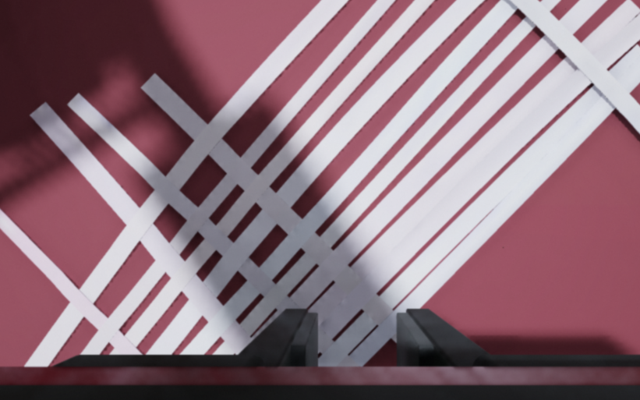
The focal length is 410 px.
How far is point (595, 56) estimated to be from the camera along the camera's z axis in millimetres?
181

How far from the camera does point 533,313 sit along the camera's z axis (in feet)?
0.580

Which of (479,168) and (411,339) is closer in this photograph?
(411,339)

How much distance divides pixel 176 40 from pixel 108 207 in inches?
3.28

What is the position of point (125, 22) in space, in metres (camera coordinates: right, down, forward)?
(-0.090, -0.083, 0.201)

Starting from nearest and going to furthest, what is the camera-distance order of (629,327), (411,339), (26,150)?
(411,339)
(629,327)
(26,150)

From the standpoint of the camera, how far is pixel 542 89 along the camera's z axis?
184 mm

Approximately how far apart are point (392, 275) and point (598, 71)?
5.17 inches

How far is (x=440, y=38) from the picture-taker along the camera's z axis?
188 millimetres

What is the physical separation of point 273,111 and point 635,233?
176 mm

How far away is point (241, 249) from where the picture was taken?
0.186 metres

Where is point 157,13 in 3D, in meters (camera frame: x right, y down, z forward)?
(-0.076, -0.087, 0.200)

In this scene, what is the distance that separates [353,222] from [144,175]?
0.322ft

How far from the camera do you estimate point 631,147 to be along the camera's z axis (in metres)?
0.180

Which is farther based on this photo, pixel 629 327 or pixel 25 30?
pixel 25 30

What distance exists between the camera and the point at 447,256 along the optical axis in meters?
0.181

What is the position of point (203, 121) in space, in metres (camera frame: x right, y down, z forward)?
(-0.053, -0.036, 0.193)

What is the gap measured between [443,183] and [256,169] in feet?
0.282

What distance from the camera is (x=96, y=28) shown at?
0.201m

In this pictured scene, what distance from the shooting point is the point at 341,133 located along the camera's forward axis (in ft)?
0.617

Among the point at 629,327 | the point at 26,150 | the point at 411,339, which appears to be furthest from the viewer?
the point at 26,150

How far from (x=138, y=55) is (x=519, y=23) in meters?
0.178

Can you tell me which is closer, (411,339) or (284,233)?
(411,339)
